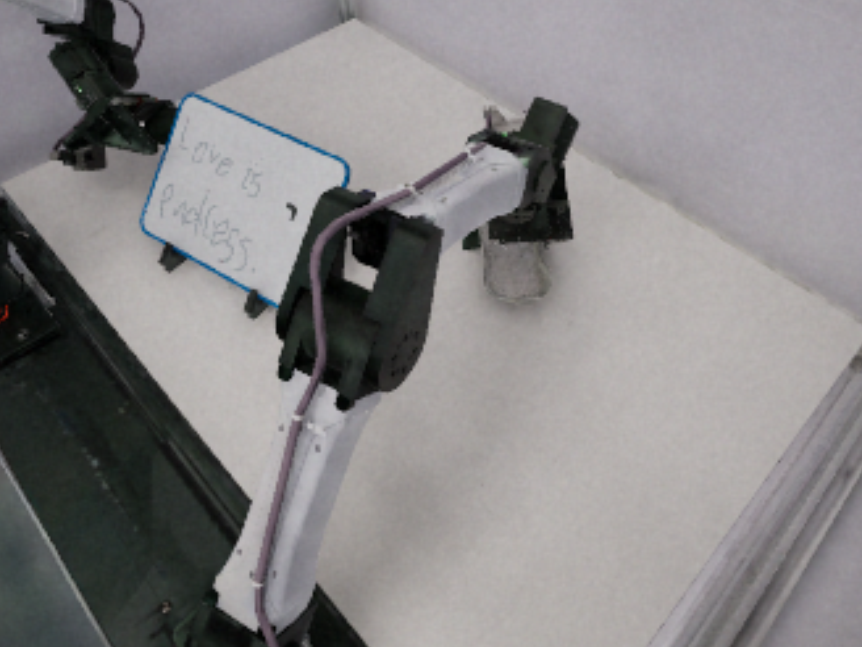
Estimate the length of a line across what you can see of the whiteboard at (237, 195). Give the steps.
True size ≈ 21.5 cm
Opposite edges: (202, 266), (272, 126)
Size in the image = √((272 - 202)² + (266 - 126)²) = 157 px
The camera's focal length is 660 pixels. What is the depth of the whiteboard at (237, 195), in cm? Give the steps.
Depth = focal length × true size / size in the image = 660 × 21.5 / 157 = 90.4 cm
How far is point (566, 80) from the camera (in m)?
1.082
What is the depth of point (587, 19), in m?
0.982
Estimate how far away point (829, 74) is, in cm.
77.2
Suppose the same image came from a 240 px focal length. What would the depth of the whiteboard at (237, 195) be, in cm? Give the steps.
Depth = focal length × true size / size in the image = 240 × 21.5 / 157 = 32.9 cm
